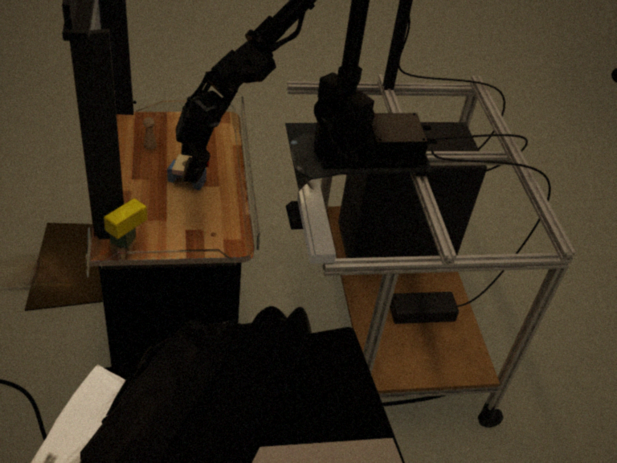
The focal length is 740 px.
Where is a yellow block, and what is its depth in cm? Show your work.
Pixel: (136, 215)
Edge pixels: (106, 231), (145, 205)
Apparent size = √((145 − 106)² + (231 − 205)²) = 47 px
Real size ≈ 6.9 cm
Depth = focal length × real size / apparent size = 740 × 6.9 / 47 = 108.6 cm
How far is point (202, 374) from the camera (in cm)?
101.7
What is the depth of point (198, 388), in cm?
100.2
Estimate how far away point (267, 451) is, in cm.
99.0
